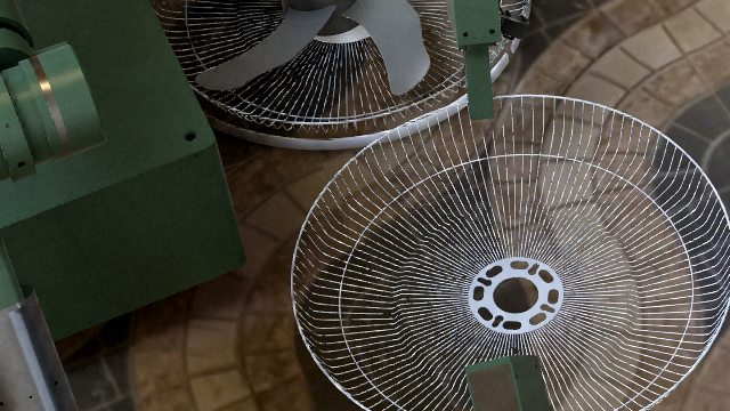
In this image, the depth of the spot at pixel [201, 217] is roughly 2.27m.
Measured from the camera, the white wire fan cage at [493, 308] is 2.29m away.
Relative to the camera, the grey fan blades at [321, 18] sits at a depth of 2.56m.
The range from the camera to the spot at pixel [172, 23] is 2.65m.
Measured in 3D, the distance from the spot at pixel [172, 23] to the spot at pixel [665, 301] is 0.66m.
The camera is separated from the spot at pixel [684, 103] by 2.49m.
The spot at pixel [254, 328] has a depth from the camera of 2.38m.
